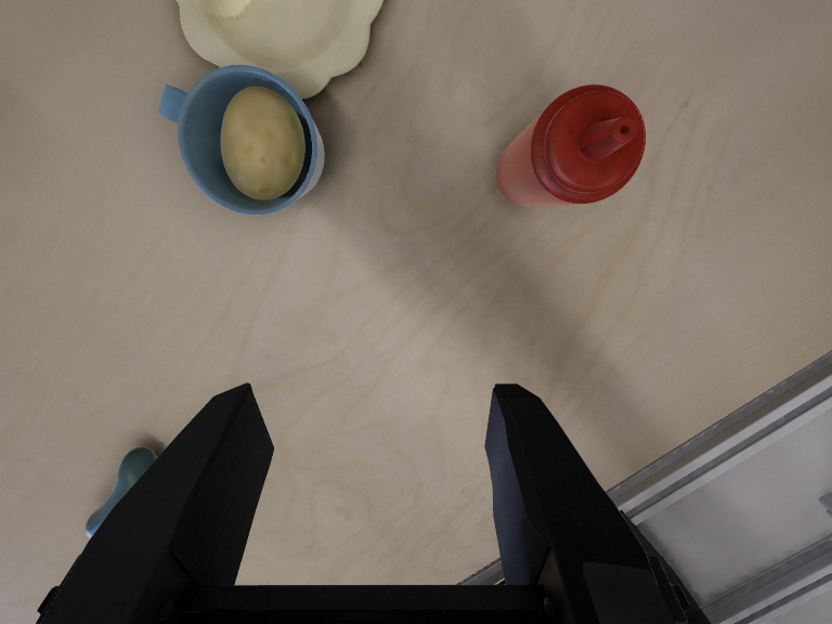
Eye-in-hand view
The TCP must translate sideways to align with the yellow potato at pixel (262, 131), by 5.5 cm to the left.
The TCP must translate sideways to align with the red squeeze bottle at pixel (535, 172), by 4.6 cm to the right.
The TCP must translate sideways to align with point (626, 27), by 10.7 cm to the right.
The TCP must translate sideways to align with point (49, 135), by 17.8 cm to the left.
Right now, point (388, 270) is 13.3 cm from the gripper tips.
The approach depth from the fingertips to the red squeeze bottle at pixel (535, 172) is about 6.3 cm.
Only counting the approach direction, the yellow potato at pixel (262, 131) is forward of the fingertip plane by 11.3 cm.
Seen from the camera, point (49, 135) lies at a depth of 20.2 cm.
